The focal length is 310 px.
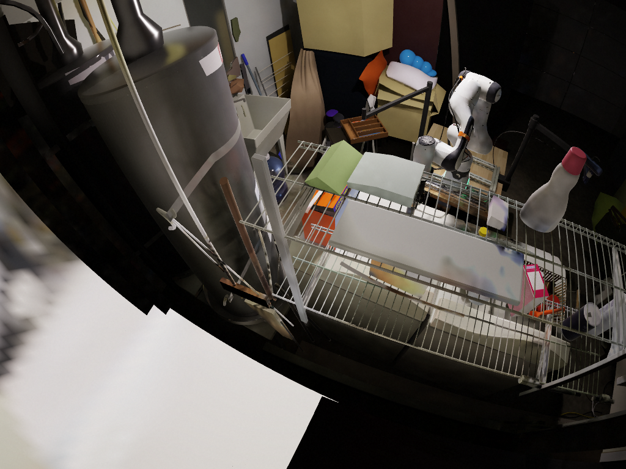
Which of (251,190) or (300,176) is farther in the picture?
(300,176)

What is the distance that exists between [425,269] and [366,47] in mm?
2417

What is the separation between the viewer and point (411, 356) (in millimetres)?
1579

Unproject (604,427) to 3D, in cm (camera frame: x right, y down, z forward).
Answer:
(124.2, 82.3, 70.0)

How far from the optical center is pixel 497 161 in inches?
72.73

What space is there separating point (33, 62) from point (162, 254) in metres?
1.363

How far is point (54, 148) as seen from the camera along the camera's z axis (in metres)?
0.924

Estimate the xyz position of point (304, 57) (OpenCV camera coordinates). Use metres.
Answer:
(-0.083, -1.650, 2.564)

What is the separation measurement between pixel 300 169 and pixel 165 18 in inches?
76.63

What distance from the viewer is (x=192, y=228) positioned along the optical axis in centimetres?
107.6

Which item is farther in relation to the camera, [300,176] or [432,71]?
[300,176]

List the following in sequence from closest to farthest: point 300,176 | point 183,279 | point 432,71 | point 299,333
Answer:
point 183,279 → point 299,333 → point 432,71 → point 300,176

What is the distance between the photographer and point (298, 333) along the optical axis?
2131 mm

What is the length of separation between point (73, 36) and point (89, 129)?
24.35 inches

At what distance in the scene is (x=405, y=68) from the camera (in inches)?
90.22

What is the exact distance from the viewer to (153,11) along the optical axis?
4.542ft

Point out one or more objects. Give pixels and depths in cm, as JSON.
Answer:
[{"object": "pale grey block", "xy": [384, 172], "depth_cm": 68.2}, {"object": "light green block", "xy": [333, 176], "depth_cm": 69.8}]

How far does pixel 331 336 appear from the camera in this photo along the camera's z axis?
2.021 metres
